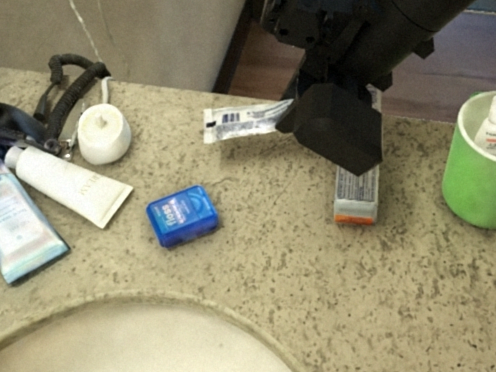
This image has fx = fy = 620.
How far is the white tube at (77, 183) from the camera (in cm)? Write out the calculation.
Actual size ≈ 9.7 cm
Opposite edges: (23, 151), (117, 208)
Apparent size = √((117 - 23)² + (208 - 151)²) = 110 px
Distance from the camera = focal length × actual size / apparent size = 620 × 9.7 / 110 = 54.7 cm
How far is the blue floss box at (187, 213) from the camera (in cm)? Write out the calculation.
Actual size ≈ 5.2 cm
Opposite edges: (152, 228), (212, 204)
Apparent size = √((212 - 152)² + (228 - 204)²) = 65 px
Distance from the camera = focal length × actual size / apparent size = 620 × 5.2 / 65 = 49.6 cm
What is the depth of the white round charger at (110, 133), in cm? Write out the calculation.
Actual size ≈ 4.8 cm
Opposite edges: (78, 138), (130, 130)
Apparent size = √((130 - 78)² + (138 - 130)²) = 53 px
Distance from the camera = focal length × actual size / apparent size = 620 × 4.8 / 53 = 56.2 cm
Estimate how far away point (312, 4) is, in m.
0.409
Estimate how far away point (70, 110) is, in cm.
61.7
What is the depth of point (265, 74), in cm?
192.0
